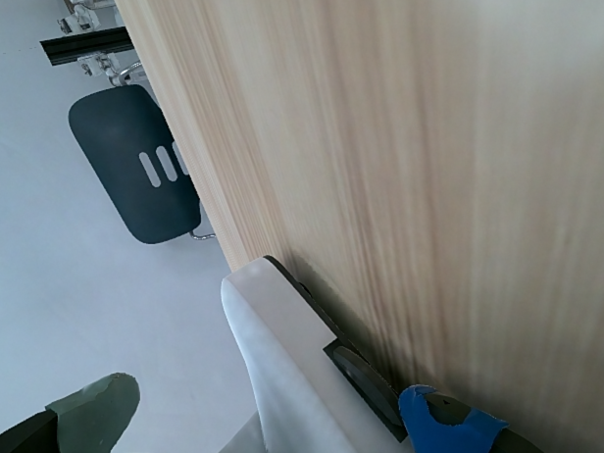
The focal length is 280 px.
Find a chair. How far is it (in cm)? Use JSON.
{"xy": [171, 205], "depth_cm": 93.1}
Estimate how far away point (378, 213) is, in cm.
9.4
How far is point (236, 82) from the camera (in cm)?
12.8
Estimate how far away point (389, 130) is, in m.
0.077
